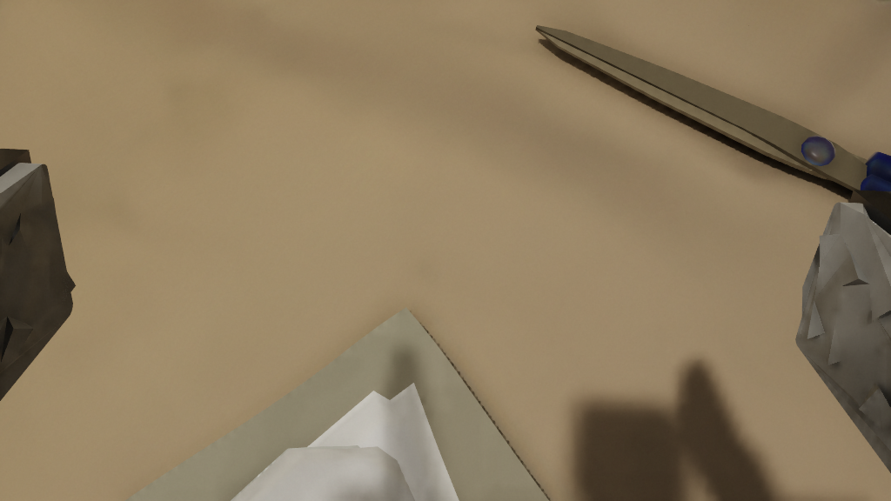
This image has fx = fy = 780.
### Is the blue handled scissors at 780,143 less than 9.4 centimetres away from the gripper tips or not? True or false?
false

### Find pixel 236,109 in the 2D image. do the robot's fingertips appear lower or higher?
lower

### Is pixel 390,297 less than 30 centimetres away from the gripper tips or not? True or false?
true

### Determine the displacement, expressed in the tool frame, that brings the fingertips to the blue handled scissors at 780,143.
10.7 centimetres right, 4.8 centimetres down and 17.2 centimetres forward

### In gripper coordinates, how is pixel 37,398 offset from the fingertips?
11.5 centimetres left, 10.5 centimetres down and 11.7 centimetres forward

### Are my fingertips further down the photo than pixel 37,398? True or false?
false

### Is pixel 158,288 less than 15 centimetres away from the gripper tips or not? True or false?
false

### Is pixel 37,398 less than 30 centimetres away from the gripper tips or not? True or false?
true

